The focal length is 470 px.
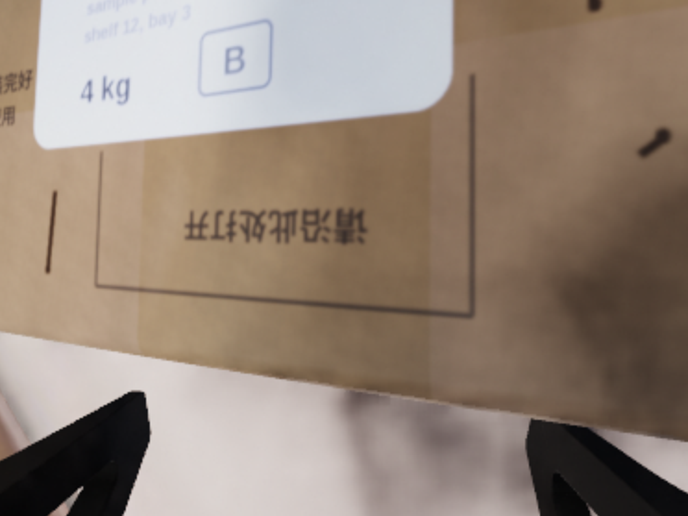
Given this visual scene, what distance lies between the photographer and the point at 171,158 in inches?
2.82

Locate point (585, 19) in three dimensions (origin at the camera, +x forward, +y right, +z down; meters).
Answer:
(0.047, 0.025, -0.025)

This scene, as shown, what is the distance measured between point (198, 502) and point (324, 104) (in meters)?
0.190

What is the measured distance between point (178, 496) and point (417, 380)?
0.609ft

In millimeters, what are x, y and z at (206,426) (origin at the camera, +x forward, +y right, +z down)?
(198, -55, 67)

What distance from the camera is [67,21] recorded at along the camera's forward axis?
0.082 metres

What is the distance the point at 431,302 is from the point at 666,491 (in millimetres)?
51

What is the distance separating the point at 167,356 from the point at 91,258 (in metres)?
0.022

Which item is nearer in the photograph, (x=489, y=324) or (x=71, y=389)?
(x=489, y=324)

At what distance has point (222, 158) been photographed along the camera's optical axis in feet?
0.221

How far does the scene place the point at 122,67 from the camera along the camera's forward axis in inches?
3.00

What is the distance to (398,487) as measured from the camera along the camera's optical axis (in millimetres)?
163

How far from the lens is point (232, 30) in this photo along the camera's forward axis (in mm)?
67

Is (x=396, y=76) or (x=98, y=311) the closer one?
(x=396, y=76)

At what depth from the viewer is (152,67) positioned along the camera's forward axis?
0.241ft

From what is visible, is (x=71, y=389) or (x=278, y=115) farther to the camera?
(x=71, y=389)

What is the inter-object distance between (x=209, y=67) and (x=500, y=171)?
0.045 meters

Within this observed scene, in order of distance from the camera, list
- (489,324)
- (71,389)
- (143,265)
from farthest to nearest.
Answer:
(71,389)
(143,265)
(489,324)

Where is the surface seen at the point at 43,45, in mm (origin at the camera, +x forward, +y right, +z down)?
(85, -55, -39)

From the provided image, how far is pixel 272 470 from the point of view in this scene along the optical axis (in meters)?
0.184

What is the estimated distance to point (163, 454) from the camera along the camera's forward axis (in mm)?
207

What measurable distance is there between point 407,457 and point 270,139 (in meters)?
0.131

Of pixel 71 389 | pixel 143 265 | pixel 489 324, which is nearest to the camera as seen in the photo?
pixel 489 324
